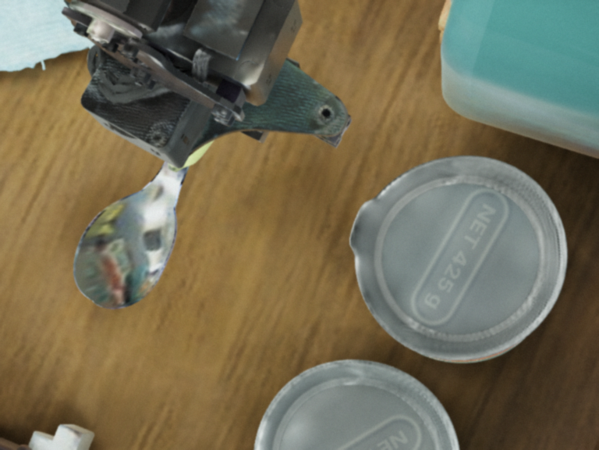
distance from camera to the spot at column 82, row 360? In inches, please.
Approx. 27.8 inches.

What's the camera depth reading for the spot at column 166, row 359? In inches, please.
Approx. 27.7 inches.

Please compute the straight-line distance between the spot at column 305, row 83 and the spot at column 166, row 359. In inches, please.
Approx. 5.8 inches.

Which has the larger distance to the camera, the spot at column 449, row 80 or the spot at column 150, row 37?
The spot at column 449, row 80.

At what distance from the camera does the spot at column 469, row 254 appear? In inches, please.
Approx. 24.4 inches.

Checking: how far is the spot at column 347, row 266 from my camera right now? In inches, please.
Approx. 27.6 inches.

Let me check the distance from the spot at column 150, row 37 to the spot at column 82, row 360. In inches, please.
Approx. 8.4 inches.

From where this photo was taken, how far away is the spot at column 305, row 83? In inches, please.
Approx. 23.6 inches.

